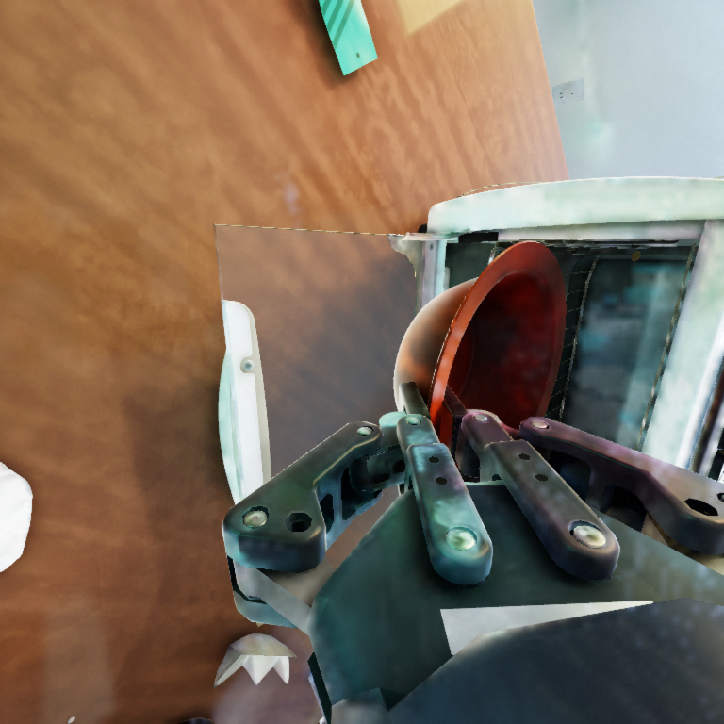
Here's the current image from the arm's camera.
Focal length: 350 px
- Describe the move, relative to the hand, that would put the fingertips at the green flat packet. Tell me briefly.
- It's 39mm to the left, 206mm up and 115mm forward.
